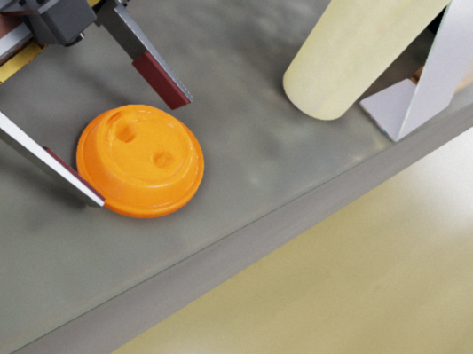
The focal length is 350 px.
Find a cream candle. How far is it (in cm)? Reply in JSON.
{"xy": [321, 87], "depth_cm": 31.1}
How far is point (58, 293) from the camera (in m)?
0.197
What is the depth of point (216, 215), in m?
0.253
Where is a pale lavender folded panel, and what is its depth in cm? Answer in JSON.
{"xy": [443, 64], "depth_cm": 32.8}
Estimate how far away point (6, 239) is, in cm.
20.3
